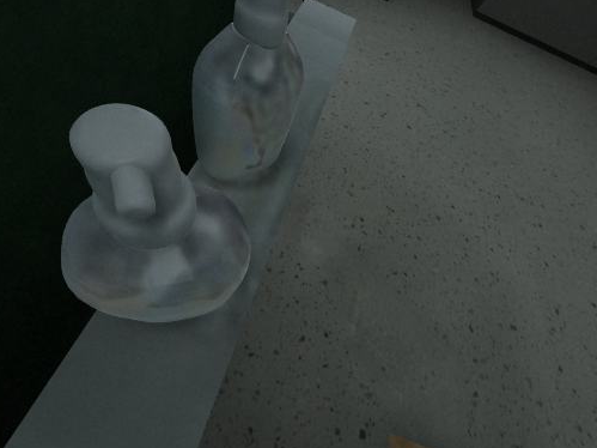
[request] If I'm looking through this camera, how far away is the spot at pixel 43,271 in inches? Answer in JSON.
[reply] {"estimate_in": 6.6}
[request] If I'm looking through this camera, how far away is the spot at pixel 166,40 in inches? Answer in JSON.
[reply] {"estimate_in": 8.8}
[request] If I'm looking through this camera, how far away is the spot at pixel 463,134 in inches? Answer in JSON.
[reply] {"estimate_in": 51.1}
